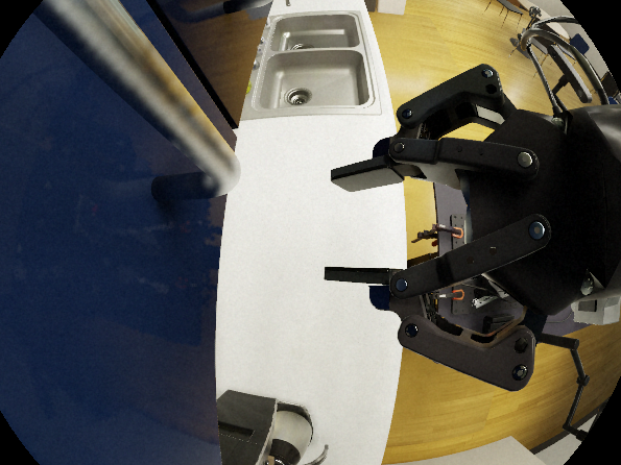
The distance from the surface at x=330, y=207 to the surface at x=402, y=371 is 129.4 centimetres.
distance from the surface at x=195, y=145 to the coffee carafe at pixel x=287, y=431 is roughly 69.2 centimetres
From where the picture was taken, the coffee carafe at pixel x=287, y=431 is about 47.5 centimetres away.
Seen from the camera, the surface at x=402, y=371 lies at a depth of 132.4 centimetres.
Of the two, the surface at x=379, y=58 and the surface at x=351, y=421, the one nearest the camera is the surface at x=351, y=421.
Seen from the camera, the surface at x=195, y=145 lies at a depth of 3.5 centimetres.
